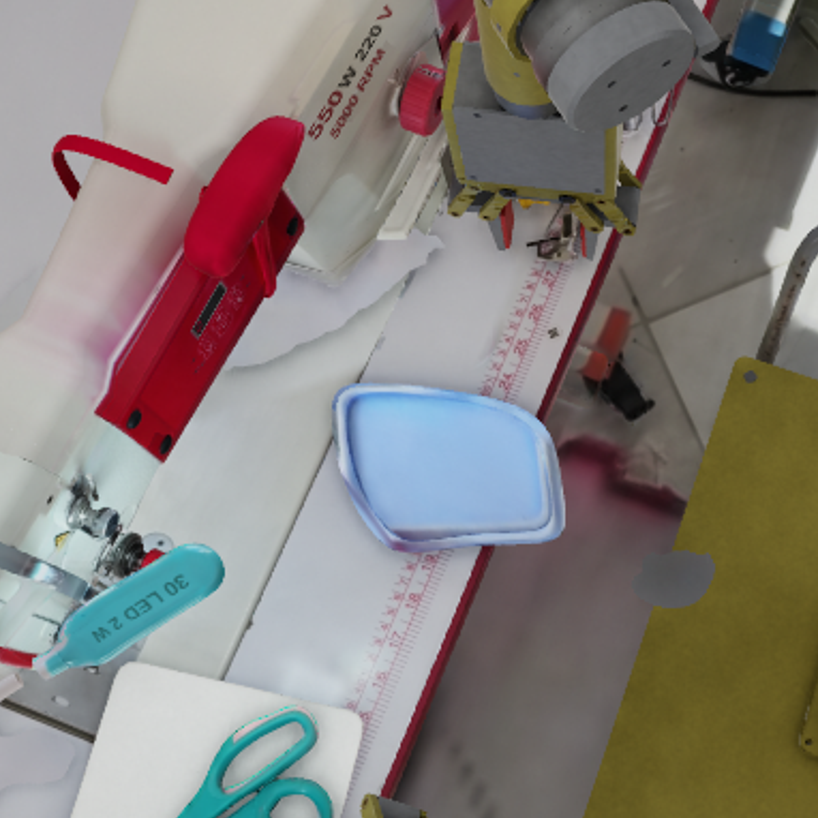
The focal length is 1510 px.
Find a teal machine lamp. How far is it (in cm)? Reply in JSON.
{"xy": [163, 592], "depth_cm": 69.5}
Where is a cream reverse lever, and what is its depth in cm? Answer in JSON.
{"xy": [418, 185], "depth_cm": 94.4}
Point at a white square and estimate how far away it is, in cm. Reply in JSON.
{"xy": [142, 767], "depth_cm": 89.5}
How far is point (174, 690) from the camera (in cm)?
91.0
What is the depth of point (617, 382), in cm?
172.1
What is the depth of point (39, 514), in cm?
72.2
